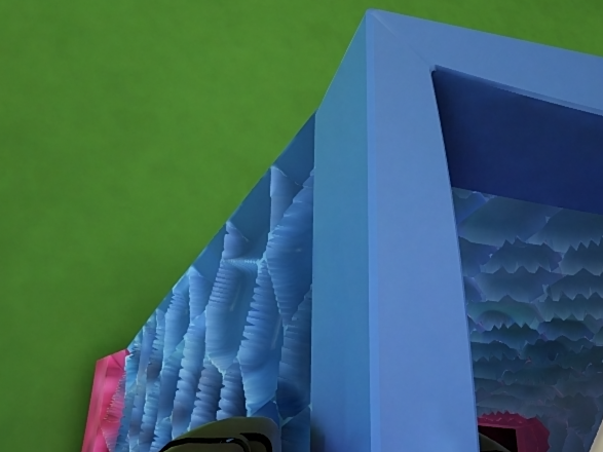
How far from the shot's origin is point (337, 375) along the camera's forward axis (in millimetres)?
78

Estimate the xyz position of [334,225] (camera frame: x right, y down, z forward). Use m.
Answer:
(0.003, 0.000, 0.087)

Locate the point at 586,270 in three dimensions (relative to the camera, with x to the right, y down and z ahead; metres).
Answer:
(0.046, 0.007, 0.134)

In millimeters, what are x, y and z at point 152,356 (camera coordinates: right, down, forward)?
(-30, 26, 167)

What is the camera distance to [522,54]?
0.297 feet

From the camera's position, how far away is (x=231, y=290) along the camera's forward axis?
0.131 meters

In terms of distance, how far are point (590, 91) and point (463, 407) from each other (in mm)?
40

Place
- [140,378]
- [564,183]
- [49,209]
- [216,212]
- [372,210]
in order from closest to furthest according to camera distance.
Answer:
[372,210]
[564,183]
[140,378]
[49,209]
[216,212]

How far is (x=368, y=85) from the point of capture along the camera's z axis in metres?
0.083

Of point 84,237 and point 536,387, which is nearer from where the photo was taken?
point 536,387

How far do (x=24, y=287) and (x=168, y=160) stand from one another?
0.060m

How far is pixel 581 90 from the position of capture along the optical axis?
91mm

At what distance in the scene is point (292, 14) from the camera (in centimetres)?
30.5

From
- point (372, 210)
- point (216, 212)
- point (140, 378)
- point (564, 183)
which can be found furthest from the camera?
point (216, 212)

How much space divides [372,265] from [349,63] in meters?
0.027

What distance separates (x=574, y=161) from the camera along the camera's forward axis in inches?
3.85

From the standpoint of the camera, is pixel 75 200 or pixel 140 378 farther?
pixel 75 200

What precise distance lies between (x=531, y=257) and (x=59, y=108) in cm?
16.8

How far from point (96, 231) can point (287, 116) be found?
0.081m

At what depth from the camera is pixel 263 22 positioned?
29.8 cm

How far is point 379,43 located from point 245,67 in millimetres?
205

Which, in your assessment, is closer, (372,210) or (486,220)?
(372,210)

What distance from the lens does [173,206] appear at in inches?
9.88
